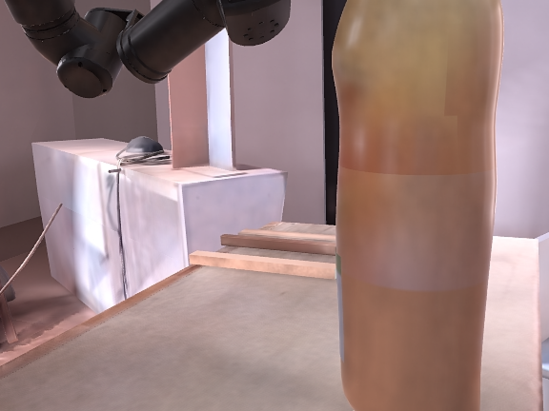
1. What is the distance between the short lath @ (x=286, y=267) and the thin batten @ (x=231, y=239), measured point to point in millimeters?
Roughly 146mm in a straight line.
2. Does the short lath @ (x=286, y=267) appear closer to the camera than the thin batten @ (x=231, y=239) in this picture? (yes/no)
yes
3. Please estimate how far the surface at (x=294, y=335) lies from the surface at (x=39, y=47). I need it in millimeters.
I'd say 529mm.
4. Which sits in front relative to the camera, the surface at (x=369, y=185) or the surface at (x=191, y=146)?
The nearer one is the surface at (x=369, y=185).
